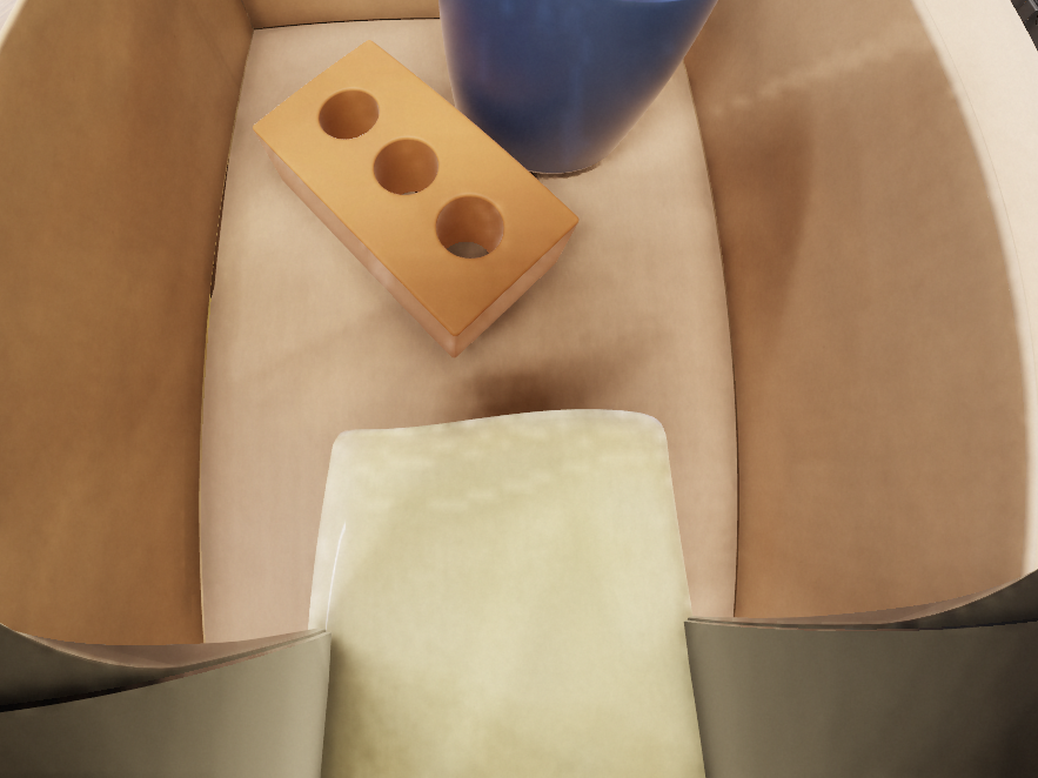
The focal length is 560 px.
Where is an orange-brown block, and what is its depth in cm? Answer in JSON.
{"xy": [466, 195], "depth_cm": 16.5}
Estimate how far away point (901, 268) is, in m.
0.105
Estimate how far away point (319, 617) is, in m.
0.088
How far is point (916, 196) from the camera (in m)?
0.097
